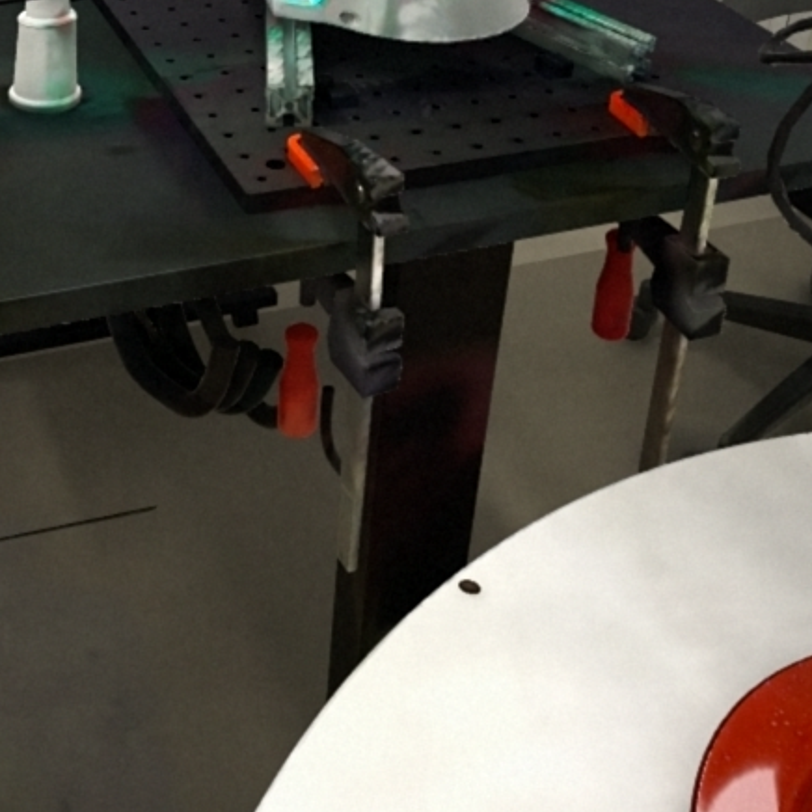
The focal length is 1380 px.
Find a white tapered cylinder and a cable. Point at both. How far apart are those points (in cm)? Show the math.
White tapered cylinder: at (45, 62), depth ≈ 77.5 cm
Cable: at (200, 403), depth ≈ 82.6 cm
Gap in the image plane ≈ 21.3 cm
Depth gap = 82.6 - 77.5 = 5.1 cm
Total distance = √(gap in the image plane² + depth gap²) = √(21.3² + 5.1²) = 21.9 cm
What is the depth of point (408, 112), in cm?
79.0
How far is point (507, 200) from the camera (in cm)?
73.6
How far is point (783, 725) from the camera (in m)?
0.57
